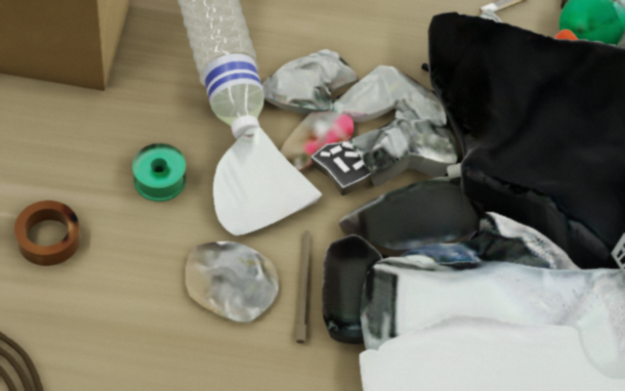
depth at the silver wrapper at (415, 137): 1.4 metres
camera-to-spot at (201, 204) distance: 1.4 metres
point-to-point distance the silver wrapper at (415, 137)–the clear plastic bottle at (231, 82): 0.2 metres
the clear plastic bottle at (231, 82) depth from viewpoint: 1.4 metres
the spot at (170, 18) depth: 1.5 metres
